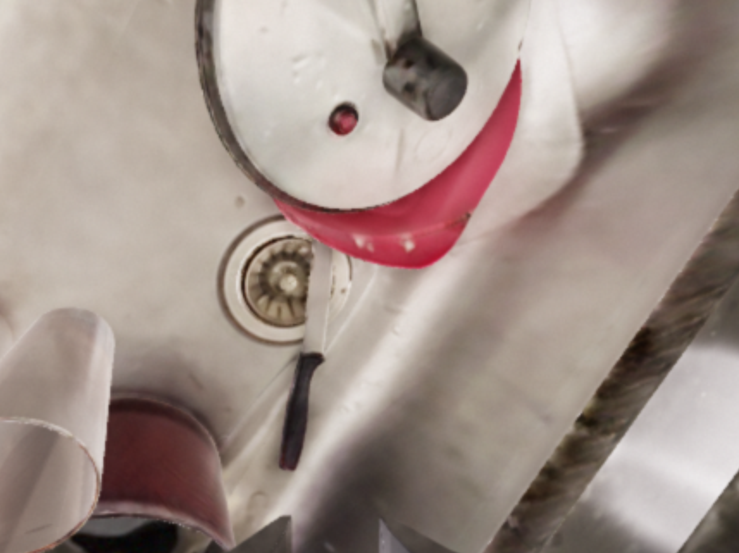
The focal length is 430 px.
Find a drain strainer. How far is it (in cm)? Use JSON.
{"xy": [288, 276], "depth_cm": 29.3}
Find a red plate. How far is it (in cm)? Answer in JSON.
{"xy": [434, 217], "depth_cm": 30.1}
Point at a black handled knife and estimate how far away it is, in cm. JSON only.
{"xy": [322, 295], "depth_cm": 30.4}
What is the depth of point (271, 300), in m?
0.31
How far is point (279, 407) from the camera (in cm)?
32.2
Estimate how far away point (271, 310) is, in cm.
30.6
